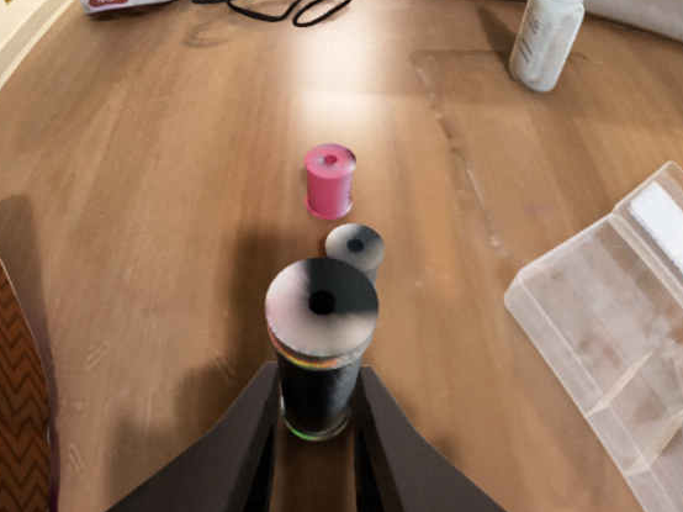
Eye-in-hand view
Which one is more distant from the lens: the loose black shoelace @ <255, 15> or the white glue bottle @ <543, 31>? Reply in plain English. -> Between the loose black shoelace @ <255, 15> and the white glue bottle @ <543, 31>, the one lying at greater depth is the loose black shoelace.
Looking at this photo, is the spot at pixel <231, 96> farther from the camera than the large black thread spool @ <329, 326>? Return a boolean. -> true
closer one? the pink-red thread spool @ <324, 200> / the spot at pixel <419, 397>
Reply in plain English. -> Of the pink-red thread spool @ <324, 200> and the spot at pixel <419, 397>, the shallower in depth is the spot at pixel <419, 397>.
Which of the two, the spot at pixel <96, 453> or the spot at pixel <69, 140>, is further from the camera? Reply in plain English. -> In this photo, of the spot at pixel <96, 453> and the spot at pixel <69, 140>, the more distant one is the spot at pixel <69, 140>.
For this image, is the camera closer to the spot at pixel <528, 9> or not, when compared with the spot at pixel <130, 363>? Return a boolean. -> false
Estimate the distance that separates the large black thread spool @ <329, 326> and the white glue bottle @ <543, 31>. (Unit: m) Reply in plain English. -> The estimated distance from the white glue bottle @ <543, 31> to the large black thread spool @ <329, 326> is 0.197 m.
Tell me how far into the scene the spot at pixel <243, 88> sits, measured from the camera. (Unit: m) Reply in plain English. -> The spot at pixel <243, 88> appears at a camera distance of 0.212 m.
